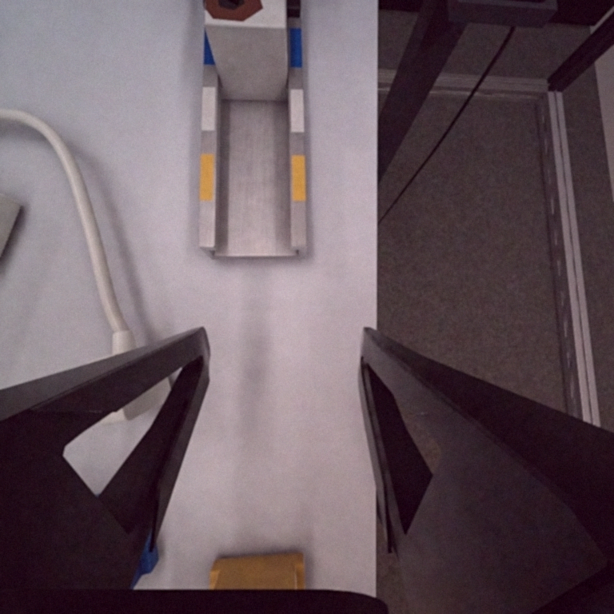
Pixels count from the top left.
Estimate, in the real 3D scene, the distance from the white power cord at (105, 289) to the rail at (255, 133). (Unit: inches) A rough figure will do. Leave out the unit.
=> 6
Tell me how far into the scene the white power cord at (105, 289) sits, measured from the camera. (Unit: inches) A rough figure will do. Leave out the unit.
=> 6
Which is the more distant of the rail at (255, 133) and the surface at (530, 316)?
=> surface at (530, 316)
